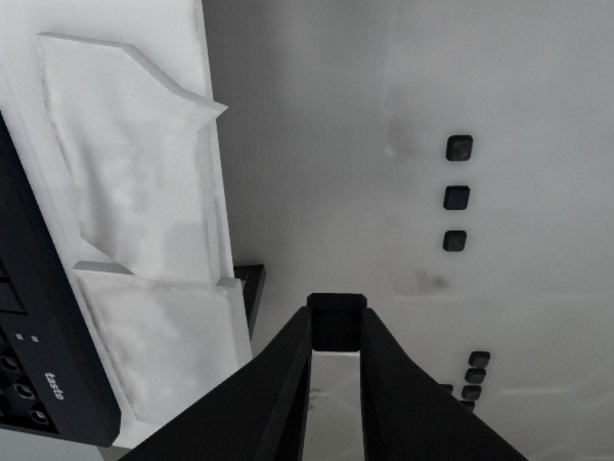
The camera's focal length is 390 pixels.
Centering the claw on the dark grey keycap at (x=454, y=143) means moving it 3 inches to the right and 0 inches up.
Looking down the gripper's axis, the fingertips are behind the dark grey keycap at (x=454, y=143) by 7 inches.
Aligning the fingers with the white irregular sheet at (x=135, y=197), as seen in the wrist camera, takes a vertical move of 1 inch up.
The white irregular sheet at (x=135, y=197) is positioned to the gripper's left.
